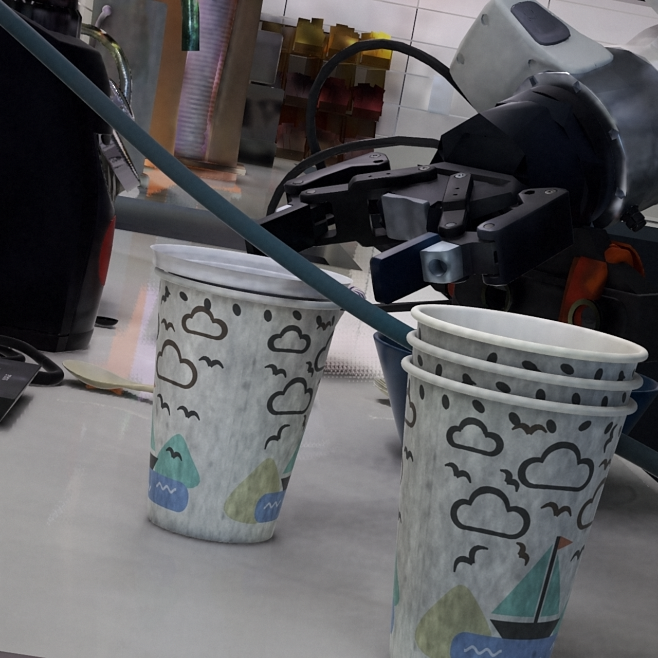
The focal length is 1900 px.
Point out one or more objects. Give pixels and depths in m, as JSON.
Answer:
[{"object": "cream spoon", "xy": [105, 381], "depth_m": 1.196}, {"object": "patterned paper cup", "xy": [205, 398], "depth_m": 0.835}, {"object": "dark teal cable", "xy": [76, 79], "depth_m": 0.832}]

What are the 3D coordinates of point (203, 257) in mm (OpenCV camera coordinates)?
(-59, -34, 901)

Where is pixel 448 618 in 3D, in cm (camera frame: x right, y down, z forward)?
(4.3, 10.5, 68.8)

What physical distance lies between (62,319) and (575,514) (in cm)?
65.7

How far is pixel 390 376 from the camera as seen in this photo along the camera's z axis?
1.131 meters

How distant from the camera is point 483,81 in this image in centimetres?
100.0

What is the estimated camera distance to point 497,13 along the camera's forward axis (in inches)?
38.33

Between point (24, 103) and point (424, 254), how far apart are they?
0.489 m

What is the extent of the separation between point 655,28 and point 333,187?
207 millimetres

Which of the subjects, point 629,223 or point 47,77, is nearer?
point 629,223

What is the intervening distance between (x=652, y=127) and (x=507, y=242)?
0.144 metres

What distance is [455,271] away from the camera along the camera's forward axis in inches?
33.58

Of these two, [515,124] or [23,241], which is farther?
[23,241]

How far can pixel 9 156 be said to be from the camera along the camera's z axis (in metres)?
1.262

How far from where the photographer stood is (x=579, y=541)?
696 millimetres

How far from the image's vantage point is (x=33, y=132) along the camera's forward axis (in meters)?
1.263

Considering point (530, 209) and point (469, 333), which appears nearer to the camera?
point (469, 333)

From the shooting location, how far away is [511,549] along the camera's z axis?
67.9 cm
